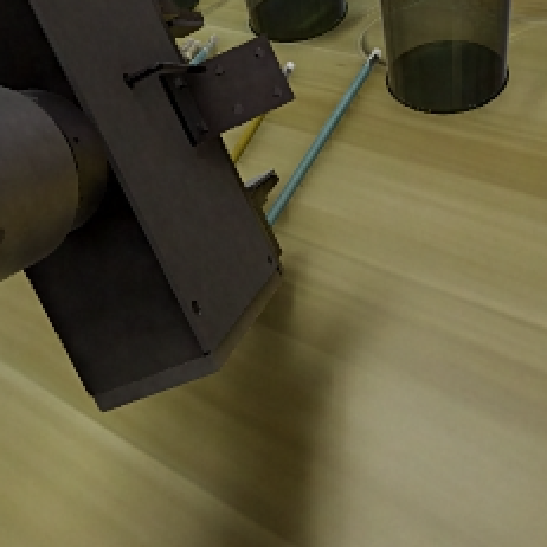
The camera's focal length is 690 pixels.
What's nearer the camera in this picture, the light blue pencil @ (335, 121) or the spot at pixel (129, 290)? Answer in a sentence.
The spot at pixel (129, 290) is the nearer one.
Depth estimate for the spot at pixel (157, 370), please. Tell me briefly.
Estimated at 20.9 cm.
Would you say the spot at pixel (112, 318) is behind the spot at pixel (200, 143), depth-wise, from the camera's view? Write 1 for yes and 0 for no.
0
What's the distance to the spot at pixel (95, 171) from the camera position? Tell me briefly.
18.5 cm.
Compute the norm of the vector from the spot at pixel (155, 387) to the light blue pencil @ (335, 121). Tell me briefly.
Estimated: 28.4 cm.
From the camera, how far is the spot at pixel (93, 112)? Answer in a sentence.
It's about 18.8 cm away.
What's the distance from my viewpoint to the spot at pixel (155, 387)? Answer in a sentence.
It's 21.1 cm away.
